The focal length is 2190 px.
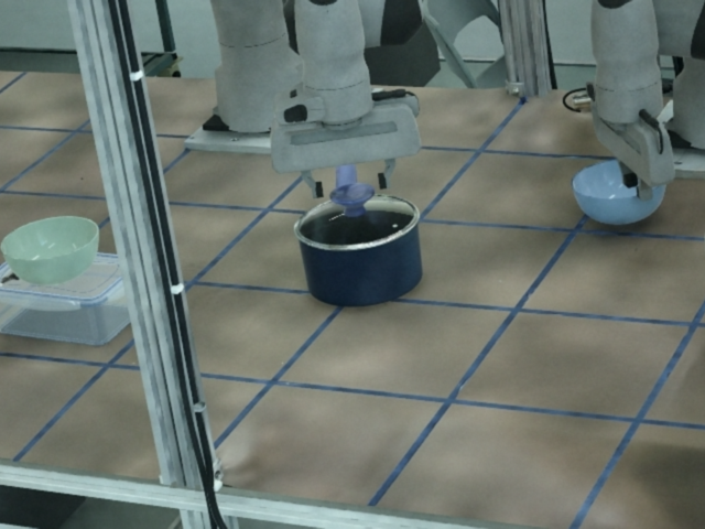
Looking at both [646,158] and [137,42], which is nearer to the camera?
[137,42]

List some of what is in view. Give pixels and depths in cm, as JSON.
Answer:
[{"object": "green bowl", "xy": [29, 258], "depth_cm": 300.8}, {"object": "dark blue saucepan", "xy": [343, 285], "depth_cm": 293.6}]

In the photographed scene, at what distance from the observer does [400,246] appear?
292.9cm

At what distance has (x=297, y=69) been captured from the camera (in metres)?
3.501

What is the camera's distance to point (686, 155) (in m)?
3.213

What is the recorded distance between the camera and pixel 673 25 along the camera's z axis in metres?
2.917

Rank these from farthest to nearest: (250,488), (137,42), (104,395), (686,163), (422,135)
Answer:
(422,135), (686,163), (104,395), (250,488), (137,42)

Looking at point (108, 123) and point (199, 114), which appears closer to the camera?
point (108, 123)

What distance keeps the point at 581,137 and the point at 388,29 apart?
0.563 meters

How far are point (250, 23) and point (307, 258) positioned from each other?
60.6 centimetres

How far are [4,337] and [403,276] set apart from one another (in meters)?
0.556

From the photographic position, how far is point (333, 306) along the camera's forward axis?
2962mm

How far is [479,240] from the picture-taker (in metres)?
3.085

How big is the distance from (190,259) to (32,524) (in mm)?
861

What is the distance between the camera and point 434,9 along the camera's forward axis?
165.07 inches

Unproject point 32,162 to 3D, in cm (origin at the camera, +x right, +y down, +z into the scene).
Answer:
(-52.1, -16.6, 356.9)

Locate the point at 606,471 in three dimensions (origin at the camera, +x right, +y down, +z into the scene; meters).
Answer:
(0.290, 0.236, 2.501)

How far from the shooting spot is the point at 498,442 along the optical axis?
2590 mm
